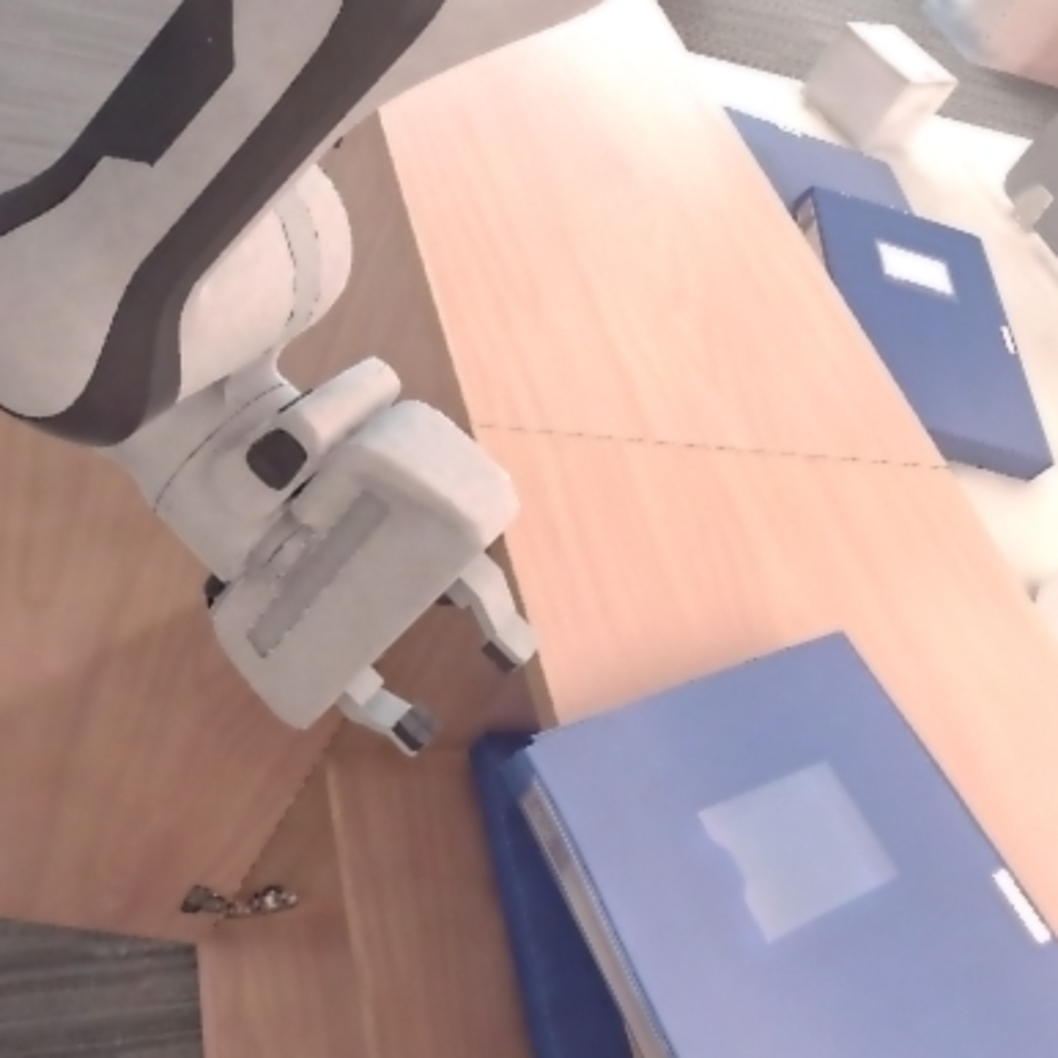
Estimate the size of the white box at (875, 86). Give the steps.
Actual size ≈ 18.0 cm
Edges: (829, 47), (923, 127)
Size in pixels = √((923 − 829)² + (127 − 47)²) = 123 px
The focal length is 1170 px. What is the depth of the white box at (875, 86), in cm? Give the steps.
Distance = focal length × actual size / size in pixels = 1170 × 18.0 / 123 = 171.2 cm
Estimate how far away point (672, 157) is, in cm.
109.6
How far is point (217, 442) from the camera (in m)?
0.519
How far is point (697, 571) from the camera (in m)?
0.722
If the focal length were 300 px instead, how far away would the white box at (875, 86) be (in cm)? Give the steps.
Distance = focal length × actual size / size in pixels = 300 × 18.0 / 123 = 43.9 cm
